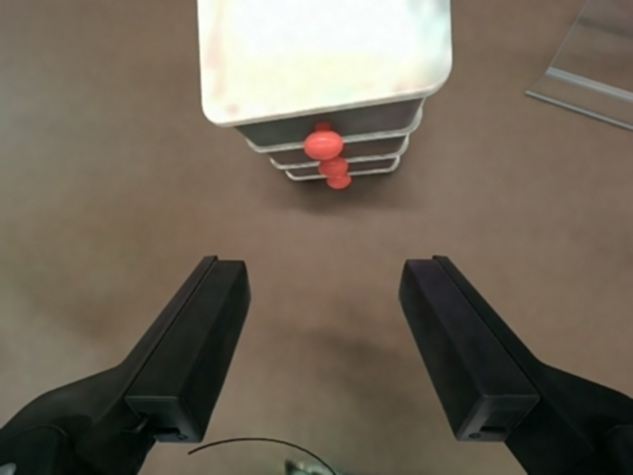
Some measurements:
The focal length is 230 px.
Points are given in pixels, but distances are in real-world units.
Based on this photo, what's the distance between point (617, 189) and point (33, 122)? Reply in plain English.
That's roughly 782 millimetres.
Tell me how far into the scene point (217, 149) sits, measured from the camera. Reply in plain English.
Its depth is about 306 millimetres.
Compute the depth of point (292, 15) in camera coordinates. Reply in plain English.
I'd estimate 123 millimetres.
